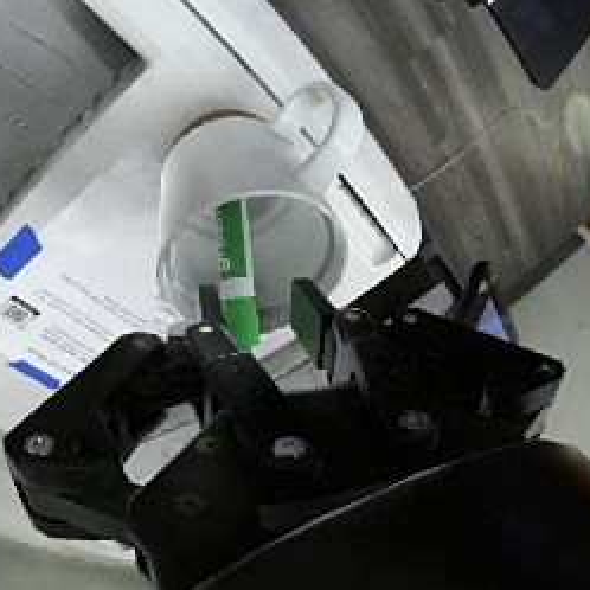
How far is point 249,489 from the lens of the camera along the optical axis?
0.238ft

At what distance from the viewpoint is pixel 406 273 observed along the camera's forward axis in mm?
655

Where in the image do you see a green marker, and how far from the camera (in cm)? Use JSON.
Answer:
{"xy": [226, 228], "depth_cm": 21.0}

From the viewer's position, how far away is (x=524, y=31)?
1.249 ft

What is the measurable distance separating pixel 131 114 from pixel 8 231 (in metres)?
0.137

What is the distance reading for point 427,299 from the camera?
539 mm

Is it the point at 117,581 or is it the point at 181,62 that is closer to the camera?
the point at 181,62

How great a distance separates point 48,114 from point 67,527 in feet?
1.092

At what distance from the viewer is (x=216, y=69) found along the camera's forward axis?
0.221 metres

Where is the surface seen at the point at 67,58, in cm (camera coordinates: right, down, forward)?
(-17.1, -17.7, 25.1)

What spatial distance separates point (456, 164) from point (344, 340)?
168.7cm

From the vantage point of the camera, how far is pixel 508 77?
53.69 inches

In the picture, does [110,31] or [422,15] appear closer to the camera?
[110,31]

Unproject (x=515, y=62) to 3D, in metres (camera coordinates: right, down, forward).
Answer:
(0.910, -0.803, 1.327)

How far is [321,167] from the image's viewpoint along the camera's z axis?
0.171 metres

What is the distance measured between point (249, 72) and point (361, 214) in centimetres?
16.2

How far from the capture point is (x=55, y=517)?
7.1cm

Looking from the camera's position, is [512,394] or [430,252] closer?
[512,394]
